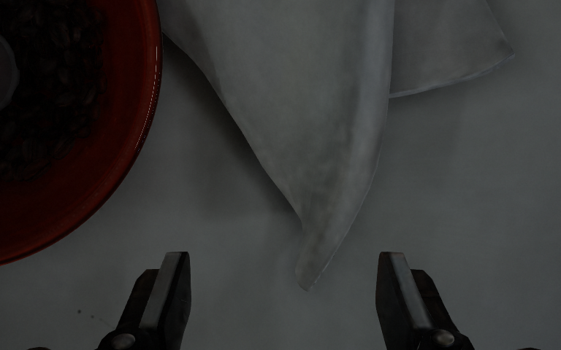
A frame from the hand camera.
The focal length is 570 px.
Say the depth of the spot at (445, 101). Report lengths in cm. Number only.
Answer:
26.5
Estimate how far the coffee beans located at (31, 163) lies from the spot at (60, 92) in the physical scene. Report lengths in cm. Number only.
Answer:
3.4
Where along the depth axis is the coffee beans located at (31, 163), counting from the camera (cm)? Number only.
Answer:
25.2
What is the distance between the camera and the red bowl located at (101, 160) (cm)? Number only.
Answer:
24.2
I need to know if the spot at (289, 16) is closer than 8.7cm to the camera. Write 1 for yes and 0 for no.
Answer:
0
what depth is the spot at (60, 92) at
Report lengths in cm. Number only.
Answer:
25.4
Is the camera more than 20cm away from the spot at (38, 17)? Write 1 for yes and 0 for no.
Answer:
1
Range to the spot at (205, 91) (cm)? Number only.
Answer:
26.4
